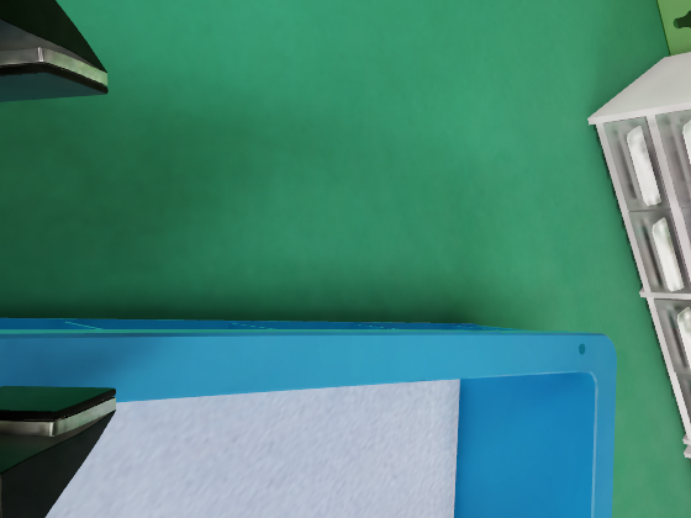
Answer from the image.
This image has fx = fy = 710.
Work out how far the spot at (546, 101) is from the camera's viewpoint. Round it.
51 cm
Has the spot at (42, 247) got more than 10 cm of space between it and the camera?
yes
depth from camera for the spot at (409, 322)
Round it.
42 cm
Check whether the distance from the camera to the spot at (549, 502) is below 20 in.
yes
